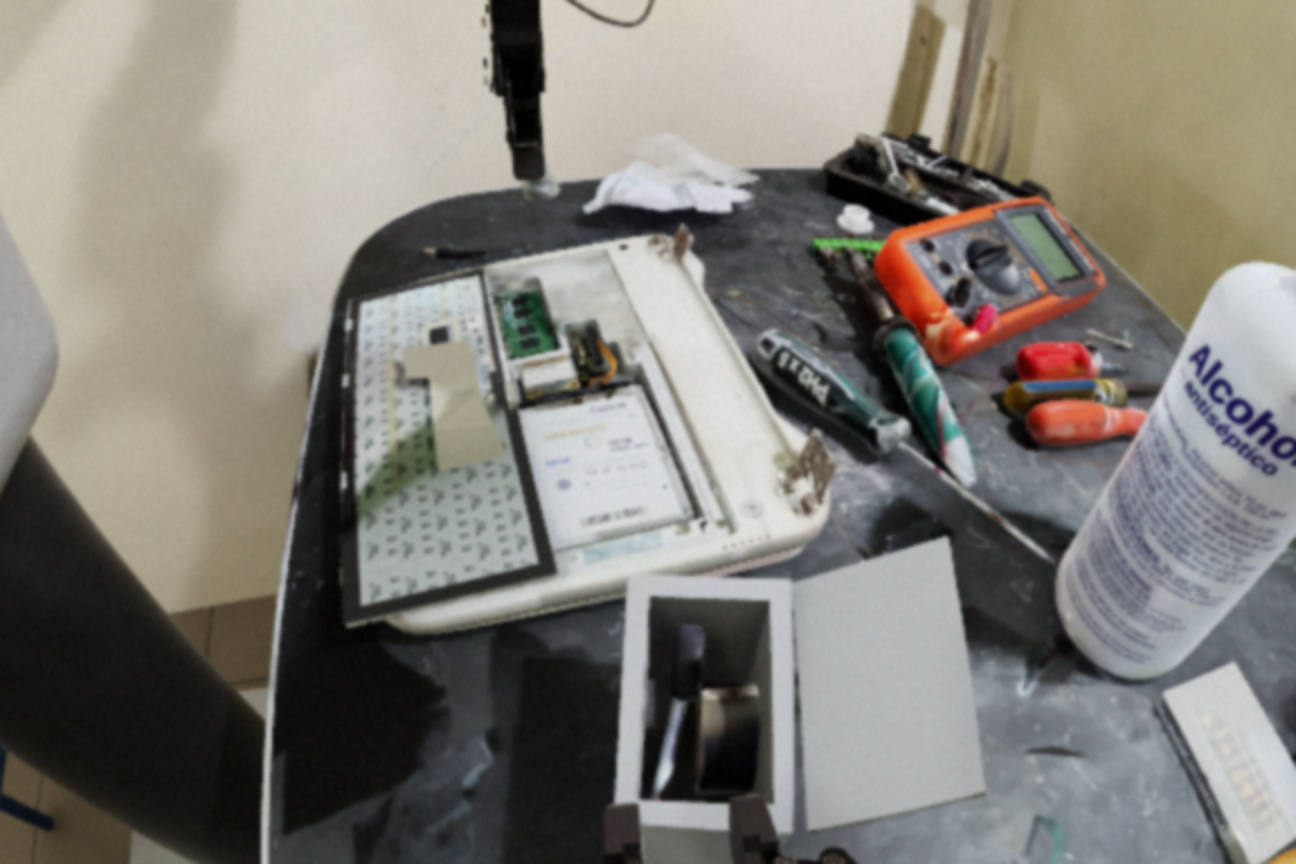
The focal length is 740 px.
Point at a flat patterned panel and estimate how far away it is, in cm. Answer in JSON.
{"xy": [419, 478], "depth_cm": 34.5}
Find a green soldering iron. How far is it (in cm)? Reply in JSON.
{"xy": [907, 367], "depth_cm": 40.9}
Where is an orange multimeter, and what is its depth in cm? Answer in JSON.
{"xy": [993, 268], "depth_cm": 43.6}
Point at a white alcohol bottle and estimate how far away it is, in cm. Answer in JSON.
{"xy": [1240, 471], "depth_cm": 19.9}
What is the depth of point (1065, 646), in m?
0.31
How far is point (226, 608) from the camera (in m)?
1.20
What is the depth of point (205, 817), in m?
0.39
